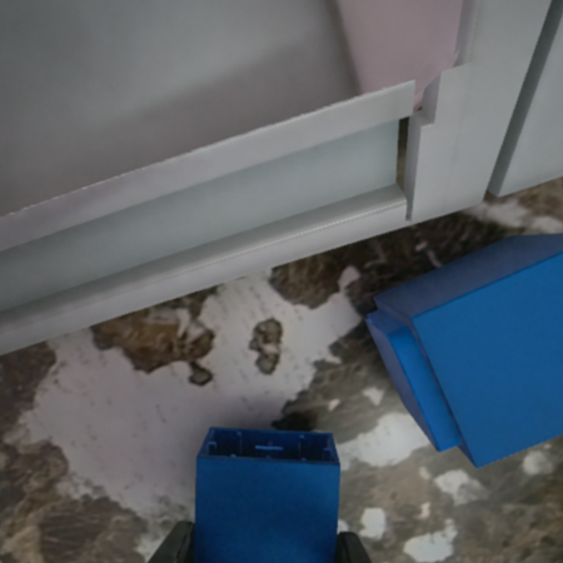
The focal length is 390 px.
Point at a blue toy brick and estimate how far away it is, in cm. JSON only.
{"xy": [502, 369], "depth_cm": 7.1}
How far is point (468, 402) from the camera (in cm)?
7.2
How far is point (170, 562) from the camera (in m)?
0.073
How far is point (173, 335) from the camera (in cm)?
10.5
